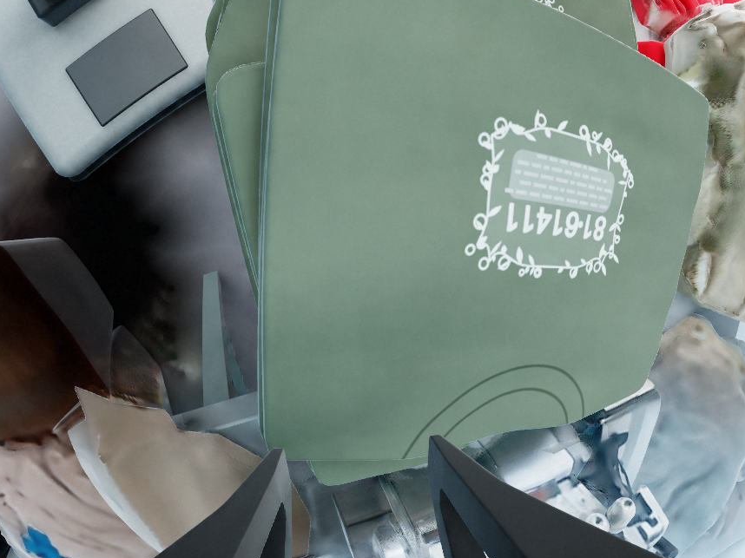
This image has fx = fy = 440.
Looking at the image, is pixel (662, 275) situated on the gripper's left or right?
Right
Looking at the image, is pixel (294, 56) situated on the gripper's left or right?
Left
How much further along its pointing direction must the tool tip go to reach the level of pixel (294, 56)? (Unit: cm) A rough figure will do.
8 cm
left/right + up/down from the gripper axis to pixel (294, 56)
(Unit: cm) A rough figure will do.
Left 2 cm, up 11 cm
